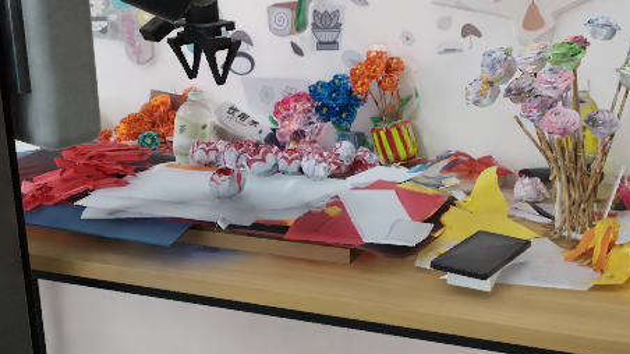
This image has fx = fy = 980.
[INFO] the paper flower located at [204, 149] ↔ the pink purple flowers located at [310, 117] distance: 21 cm
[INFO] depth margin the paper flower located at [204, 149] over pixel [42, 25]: 42 cm
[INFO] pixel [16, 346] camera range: 132 cm
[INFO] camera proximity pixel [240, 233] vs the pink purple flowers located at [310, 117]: Pixel [240, 233]
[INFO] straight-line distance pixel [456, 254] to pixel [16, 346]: 61 cm
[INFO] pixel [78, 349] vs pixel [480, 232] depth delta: 92 cm
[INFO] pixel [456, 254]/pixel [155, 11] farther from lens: Pixel [456, 254]
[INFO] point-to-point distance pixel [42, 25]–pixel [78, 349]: 122 cm
